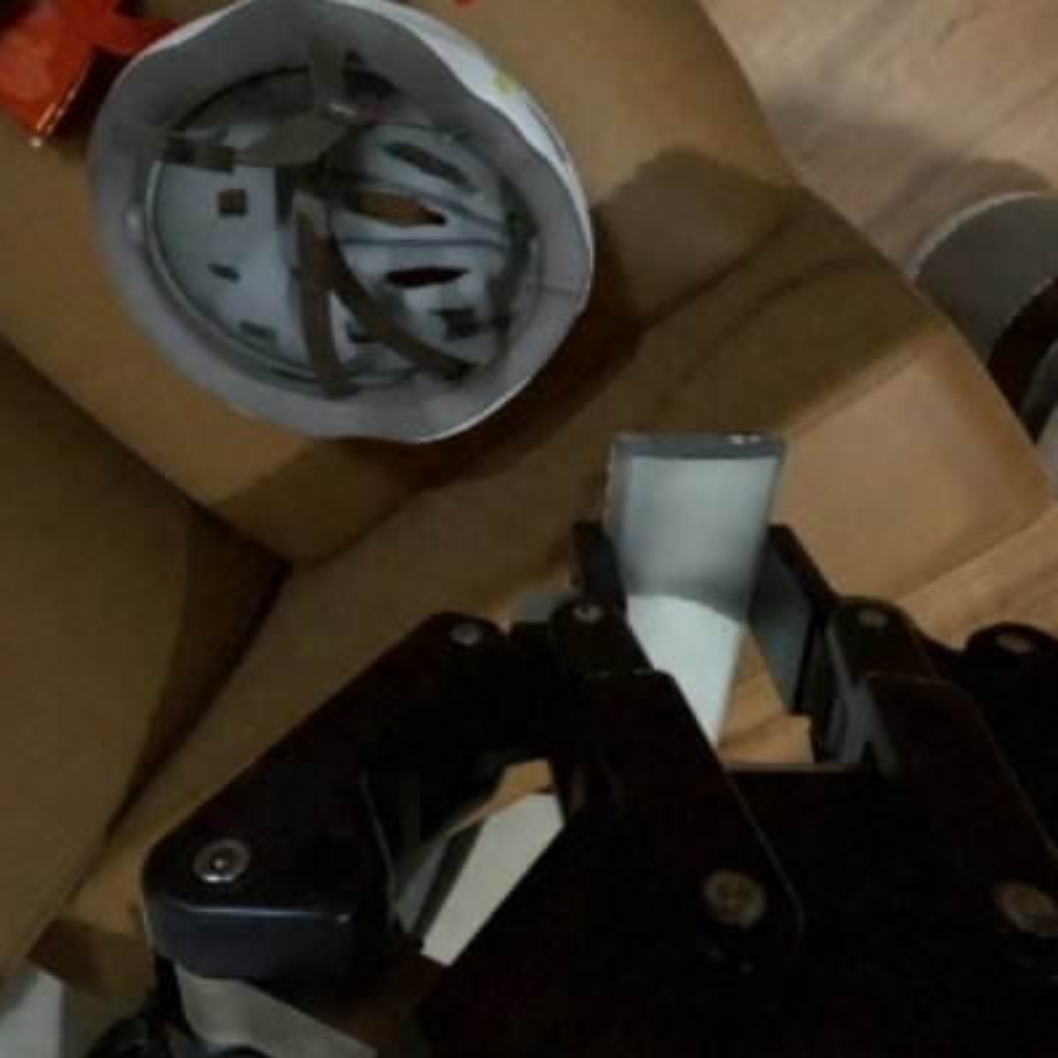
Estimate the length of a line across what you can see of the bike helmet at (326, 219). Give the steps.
True size ≈ 24.3 cm
Edge pixels: (93, 219), (589, 219)
Size in the image = 589 - 93 = 496 px
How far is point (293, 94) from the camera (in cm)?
42.6
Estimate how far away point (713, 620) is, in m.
0.166
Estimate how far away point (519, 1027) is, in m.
0.067
